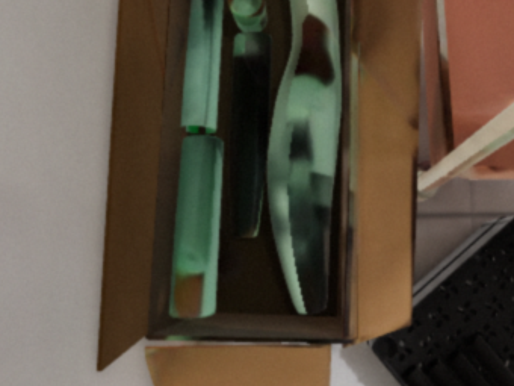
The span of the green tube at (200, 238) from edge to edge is 4 centimetres.
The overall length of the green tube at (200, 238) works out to 15 centimetres.
